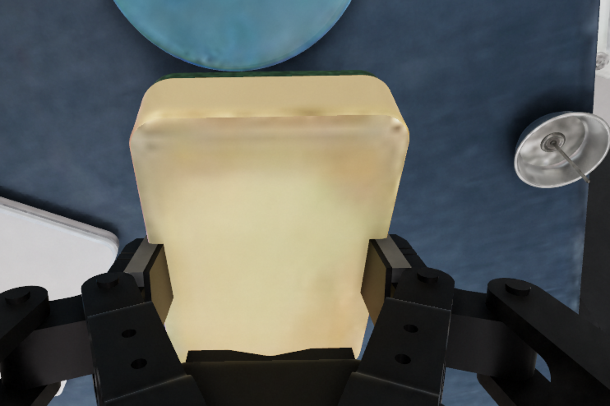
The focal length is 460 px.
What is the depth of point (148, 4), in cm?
20.1
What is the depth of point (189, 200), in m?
0.123
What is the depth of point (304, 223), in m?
0.130
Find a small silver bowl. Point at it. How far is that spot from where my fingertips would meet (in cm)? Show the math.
Where the fingertips would meet: pixel (266, 251), depth ≈ 15.3 cm
Small silver bowl: pixel (537, 163), depth ≈ 25.5 cm
Forward = object depth - fingertip depth = 25.5 - 15.3 = 10.2 cm
Right of the fingertips ≈ 15.0 cm
Down from the fingertips ≈ -3.1 cm
Distance = √(forward² + right² + down²) = √(10.2² + 15.0² + (-3.1)²) = 18.4 cm
